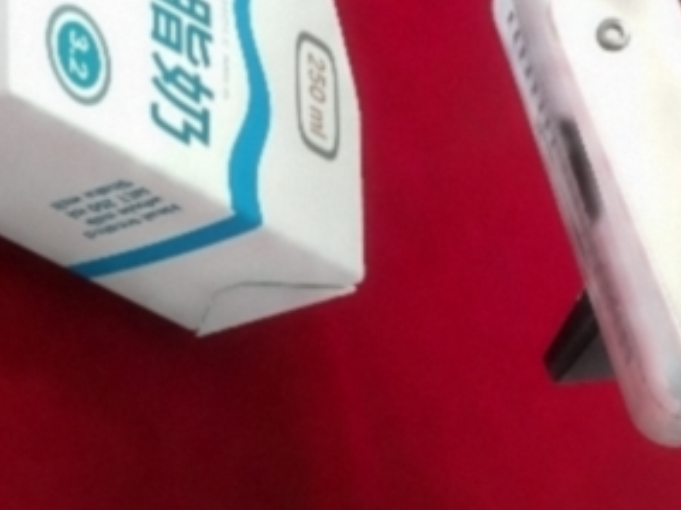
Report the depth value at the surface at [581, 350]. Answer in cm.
94.3 cm.
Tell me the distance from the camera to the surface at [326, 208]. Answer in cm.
95.7 cm.
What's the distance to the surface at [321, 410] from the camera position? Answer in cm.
102.0 cm.
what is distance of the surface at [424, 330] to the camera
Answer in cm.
105.9 cm.
